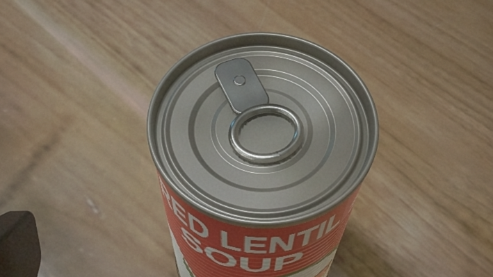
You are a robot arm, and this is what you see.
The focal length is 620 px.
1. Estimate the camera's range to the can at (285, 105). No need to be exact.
Roughly 7 in from the viewpoint.
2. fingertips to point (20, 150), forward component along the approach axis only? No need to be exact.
Around 7 in forward.
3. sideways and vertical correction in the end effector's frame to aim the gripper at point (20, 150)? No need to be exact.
Move the gripper 4 in left and 2 in down.
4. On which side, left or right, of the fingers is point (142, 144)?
Should be left.
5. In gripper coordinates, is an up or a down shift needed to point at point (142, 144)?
In the end effector's frame, the vertical direction toward point (142, 144) is down.
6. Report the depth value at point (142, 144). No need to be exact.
I'd estimate 12 in.
